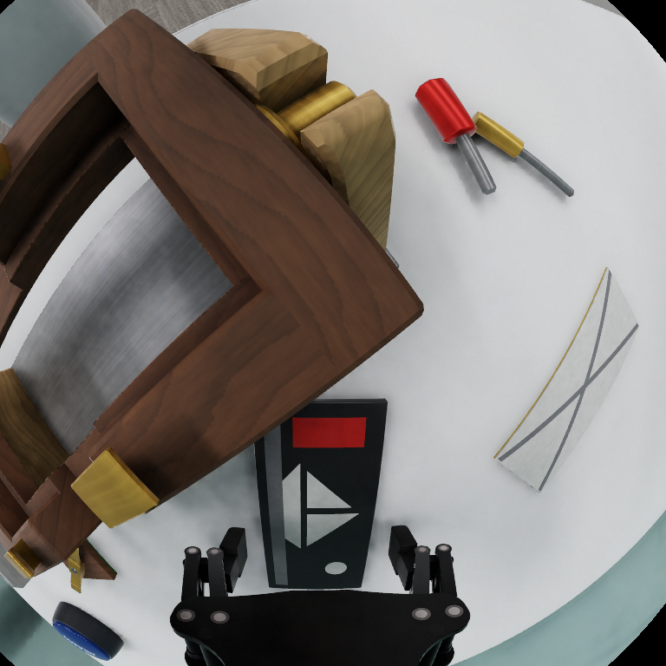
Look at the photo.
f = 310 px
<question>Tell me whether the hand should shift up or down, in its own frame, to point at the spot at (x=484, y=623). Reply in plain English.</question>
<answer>To aim directly at the spot at (x=484, y=623), the end effector must shift, in its own frame, down.</answer>
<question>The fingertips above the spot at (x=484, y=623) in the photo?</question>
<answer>Yes.</answer>
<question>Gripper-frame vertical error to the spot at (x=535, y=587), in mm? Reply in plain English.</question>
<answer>For the arm to point straight at the spot at (x=535, y=587), its up/down shift in the tool frame is 123 mm down.</answer>
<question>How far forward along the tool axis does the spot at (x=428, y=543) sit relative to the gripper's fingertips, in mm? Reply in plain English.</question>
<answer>Ignoring sideways offset, the spot at (x=428, y=543) is ahead of the fingertips along the gripper's pointing direction by 15 mm.</answer>
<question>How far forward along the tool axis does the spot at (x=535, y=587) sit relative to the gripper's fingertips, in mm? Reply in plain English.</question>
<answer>Ignoring sideways offset, the spot at (x=535, y=587) is ahead of the fingertips along the gripper's pointing direction by 37 mm.</answer>
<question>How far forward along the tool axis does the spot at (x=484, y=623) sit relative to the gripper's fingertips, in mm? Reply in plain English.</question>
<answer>Ignoring sideways offset, the spot at (x=484, y=623) is ahead of the fingertips along the gripper's pointing direction by 46 mm.</answer>
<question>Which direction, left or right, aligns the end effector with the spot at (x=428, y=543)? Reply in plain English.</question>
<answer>With respect to the fingers, the spot at (x=428, y=543) is located on the right.</answer>
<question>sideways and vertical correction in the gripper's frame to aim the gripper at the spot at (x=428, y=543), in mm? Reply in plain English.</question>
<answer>To line the gripper up with the spot at (x=428, y=543) in its own frame, it should move 63 mm right and 17 mm down.</answer>
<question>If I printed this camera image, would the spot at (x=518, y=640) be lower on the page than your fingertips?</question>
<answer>Yes.</answer>
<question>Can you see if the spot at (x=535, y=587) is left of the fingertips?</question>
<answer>no</answer>
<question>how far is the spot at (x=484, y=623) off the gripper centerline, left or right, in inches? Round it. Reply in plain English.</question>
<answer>I need to move sideways to line up with the spot at (x=484, y=623), and the move is 6 in right.</answer>
